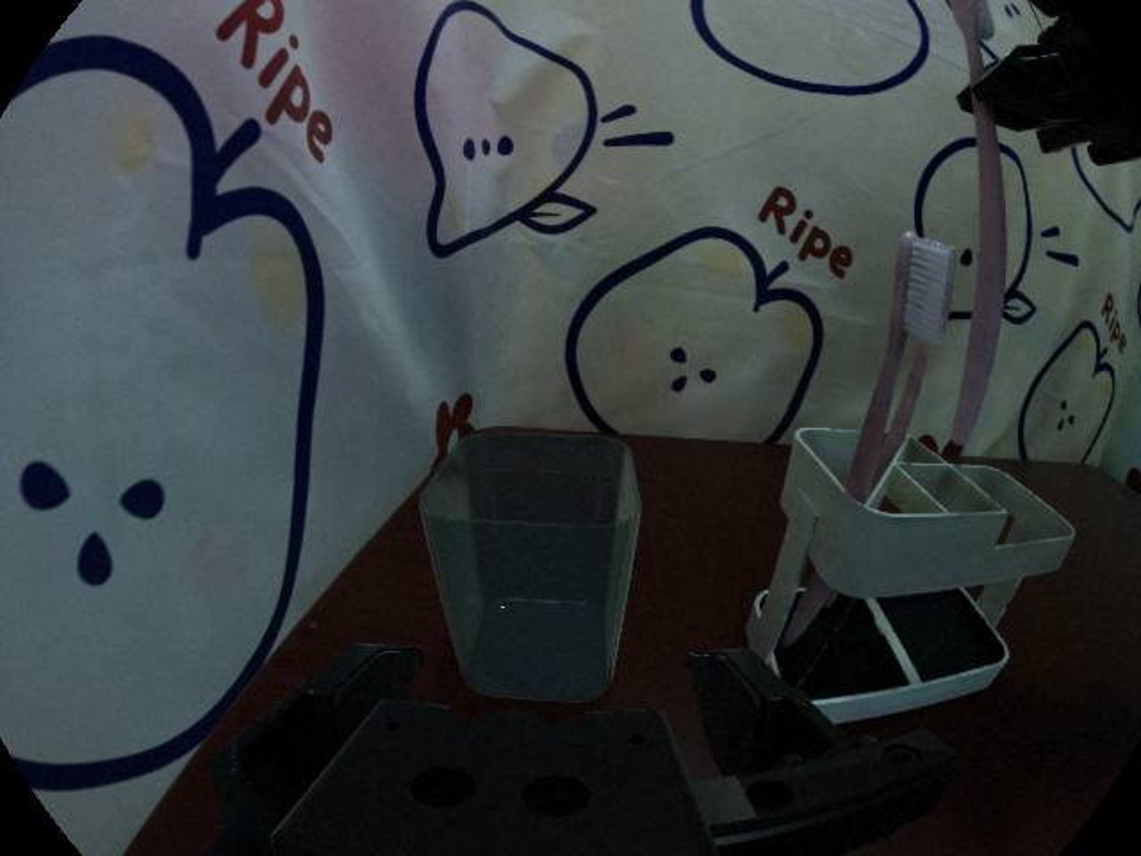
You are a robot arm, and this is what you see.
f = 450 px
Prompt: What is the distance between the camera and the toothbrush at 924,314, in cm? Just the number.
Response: 8.5

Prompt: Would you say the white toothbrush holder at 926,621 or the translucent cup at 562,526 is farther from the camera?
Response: white toothbrush holder

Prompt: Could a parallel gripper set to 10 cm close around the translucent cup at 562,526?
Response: Yes.

